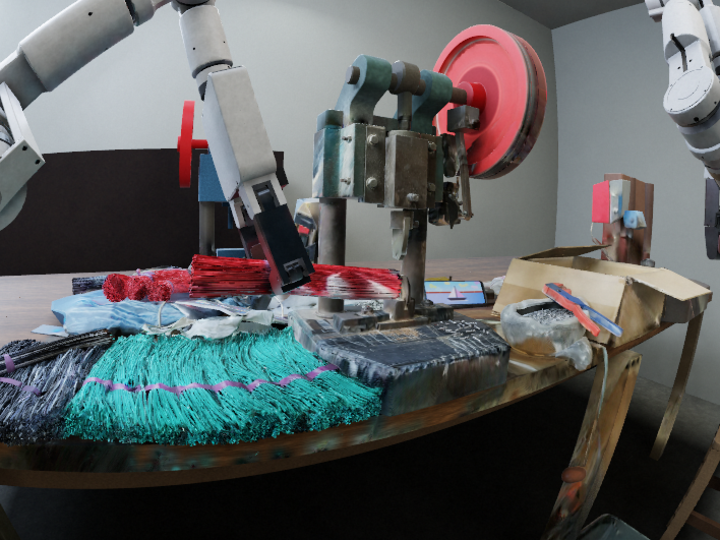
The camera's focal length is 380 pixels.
How much larger is the depth of point (x=338, y=513) than that of point (x=393, y=169) (m)? Number only. 0.657
is point (x=66, y=257) behind point (x=74, y=486) depth-wise
True or false? true
depth of point (x=37, y=224)
Answer in m. Number only. 1.111
How far from the camera would you say point (x=599, y=348) is (m)? Number only. 0.632
Need depth of point (x=109, y=175) from the camera. Answer in m. Number only. 1.223
Point (x=599, y=348) from point (x=66, y=257), distance (m)? Number only. 1.753
Tell me the distance between point (x=338, y=513) and point (x=74, y=486). Answer in m. Number only. 1.097
